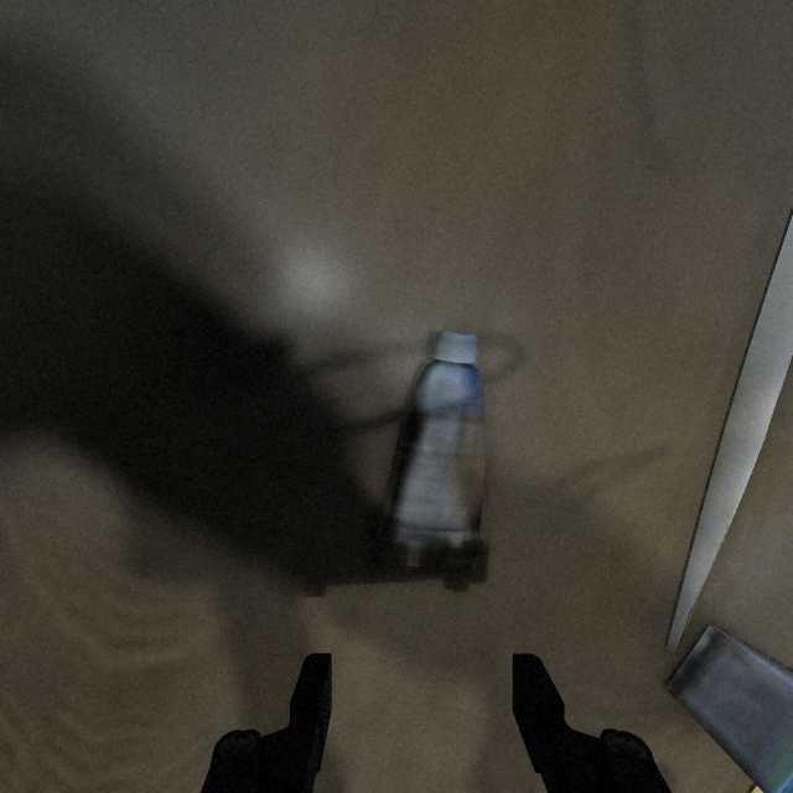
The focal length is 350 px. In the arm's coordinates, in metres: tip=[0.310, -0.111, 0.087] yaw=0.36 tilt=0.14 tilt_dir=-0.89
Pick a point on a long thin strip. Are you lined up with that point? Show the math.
Long thin strip: pixel (768, 331)
Where the gripper would land: (409, 577)
Offset right in the picture ≈ 0.149 m
Offset up in the picture ≈ 0.109 m
Picture right, in the arm's axes = (cos(yaw), sin(yaw)) = (cos(0.36), sin(0.36)) = (0.936, 0.352)
Picture up, in the arm's axes = (-sin(yaw), cos(yaw)) = (-0.352, 0.936)
Move = offset right × picture right + offset up × picture up = 0.149 × (0.936, 0.352) + 0.109 × (-0.352, 0.936) = (0.101, 0.154) m
Target = tip + move = (0.310, -0.111) + (0.101, 0.154) = (0.411, 0.043) m
Length of the move = √(0.101² + 0.154²) = 0.184 m
Lined up (within 0.02 m)? 0.184 ≥ 0.02, so no
